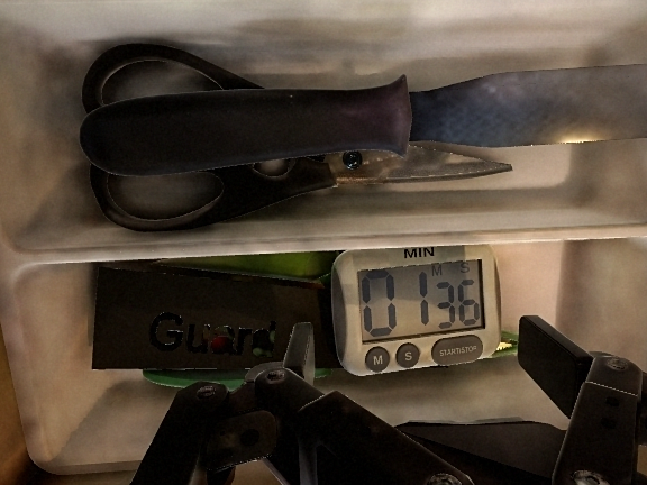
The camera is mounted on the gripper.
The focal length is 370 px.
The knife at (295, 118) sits 15cm from the camera.
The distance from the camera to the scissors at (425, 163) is 18cm.
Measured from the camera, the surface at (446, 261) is 18cm away.
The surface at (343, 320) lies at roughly 17cm from the camera.
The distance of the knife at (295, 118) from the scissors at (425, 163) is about 7cm.
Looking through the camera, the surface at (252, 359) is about 18cm away.
